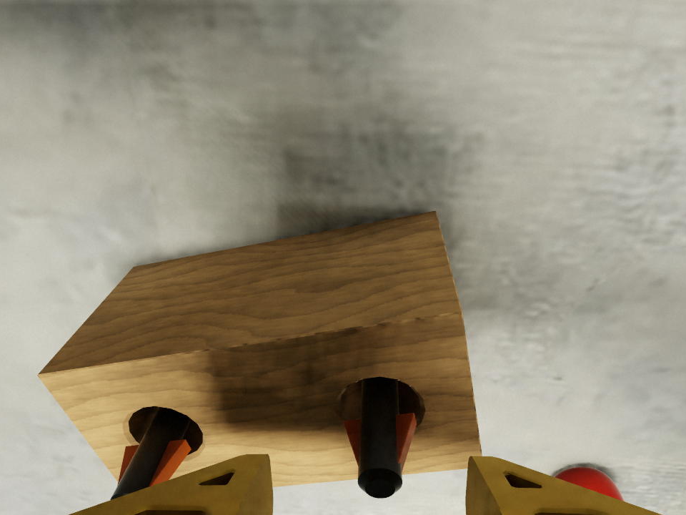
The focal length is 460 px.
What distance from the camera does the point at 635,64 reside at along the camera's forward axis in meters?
0.114

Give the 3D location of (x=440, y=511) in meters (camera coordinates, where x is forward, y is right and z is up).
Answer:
(0.211, 0.045, -0.116)

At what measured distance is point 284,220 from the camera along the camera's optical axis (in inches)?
5.59

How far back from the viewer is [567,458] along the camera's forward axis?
0.187 m

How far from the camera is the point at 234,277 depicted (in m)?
0.129

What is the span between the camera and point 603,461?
0.187 m

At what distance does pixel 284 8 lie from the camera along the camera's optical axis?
0.371 ft

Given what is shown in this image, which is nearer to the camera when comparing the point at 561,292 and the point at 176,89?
the point at 176,89

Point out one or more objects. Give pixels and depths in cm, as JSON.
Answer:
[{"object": "pin", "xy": [381, 428], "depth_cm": 9.9}]

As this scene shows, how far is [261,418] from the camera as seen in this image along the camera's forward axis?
0.113m

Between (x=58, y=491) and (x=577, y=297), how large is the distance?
0.804 ft

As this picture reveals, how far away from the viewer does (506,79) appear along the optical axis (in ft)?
0.385

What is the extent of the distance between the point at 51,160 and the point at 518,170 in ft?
0.445

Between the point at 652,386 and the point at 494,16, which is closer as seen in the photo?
the point at 494,16

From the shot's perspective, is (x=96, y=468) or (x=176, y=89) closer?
(x=176, y=89)

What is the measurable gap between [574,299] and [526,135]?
0.059 metres

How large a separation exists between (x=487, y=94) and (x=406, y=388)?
80 mm

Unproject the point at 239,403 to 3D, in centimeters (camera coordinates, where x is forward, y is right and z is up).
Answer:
(11.1, -2.5, -3.5)
